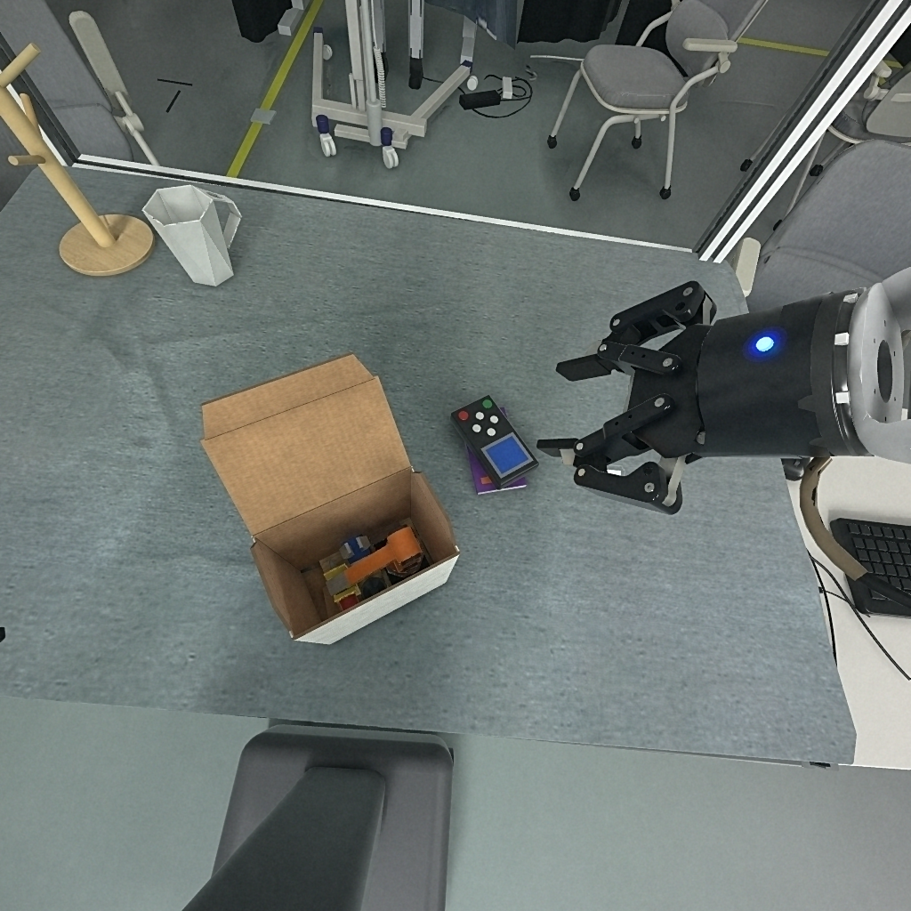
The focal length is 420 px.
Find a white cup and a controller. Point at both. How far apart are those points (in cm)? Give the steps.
White cup: pixel (207, 251), depth ≈ 55.6 cm
Controller: pixel (501, 445), depth ≈ 51.1 cm
Offset in the image plane ≈ 46.1 cm
Depth offset = 55.6 − 51.1 = 4.5 cm
Straight-line distance = √(offset in the image plane² + depth offset²) = √(46.1² + 4.5²) = 46.3 cm
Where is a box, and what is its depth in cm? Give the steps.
Position in the image: (286, 457)
Edges: (249, 531), (409, 461)
Apparent span = √((409 − 249)² + (531 − 461)²) = 175 px
Actual span ≈ 13.3 cm
Depth = focal length × actual span ÷ apparent span = 420 × 13.3 ÷ 175 = 31.9 cm
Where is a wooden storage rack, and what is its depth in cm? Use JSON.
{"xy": [121, 245], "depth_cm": 61.2}
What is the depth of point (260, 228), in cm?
66.5
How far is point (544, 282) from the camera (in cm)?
67.5
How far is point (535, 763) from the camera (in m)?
1.154
